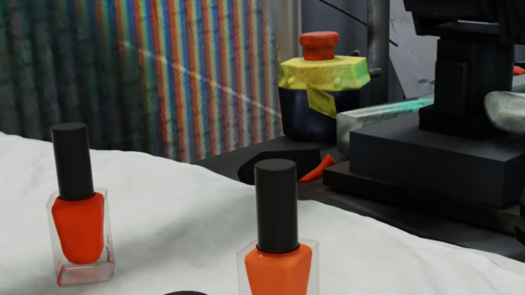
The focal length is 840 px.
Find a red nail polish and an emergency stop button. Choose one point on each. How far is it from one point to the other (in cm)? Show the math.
Red nail polish: pixel (89, 222), depth ≈ 40.8 cm
Emergency stop button: pixel (307, 82), depth ≈ 80.0 cm
Difference in the image plane ≈ 17.4 cm
Depth difference = 80.0 - 40.8 = 39.2 cm
Straight-line distance = √(difference in the image plane² + depth difference²) = √(17.4² + 39.2²) = 42.9 cm
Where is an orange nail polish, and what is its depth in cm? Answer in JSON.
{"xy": [280, 280], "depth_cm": 33.6}
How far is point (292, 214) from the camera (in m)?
0.336
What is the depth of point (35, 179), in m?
0.579
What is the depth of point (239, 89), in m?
1.795
